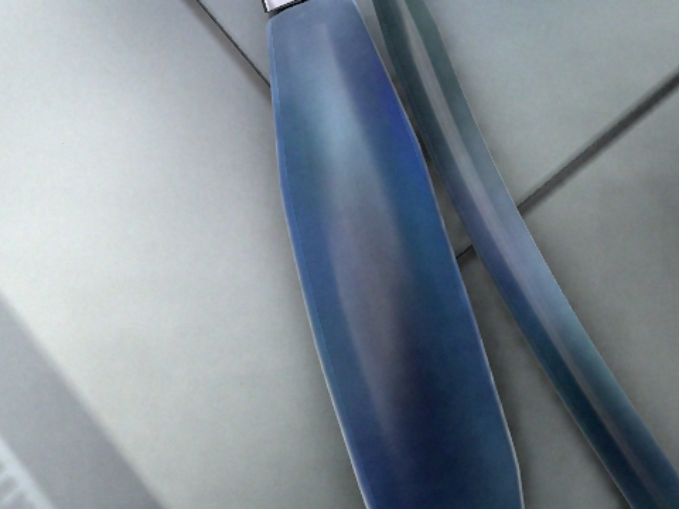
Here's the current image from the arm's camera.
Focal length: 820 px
Relative to the camera, point (485,431) sits at a depth of 0.101 m.
The scene depth at the long thin curved stick @ (589,378) is 0.106 m.
Point (290,109) lies at roughly 0.105 m from the camera.
The real-world distance between point (290,109) and the long thin curved stick @ (589,378) is approximately 0.051 m.
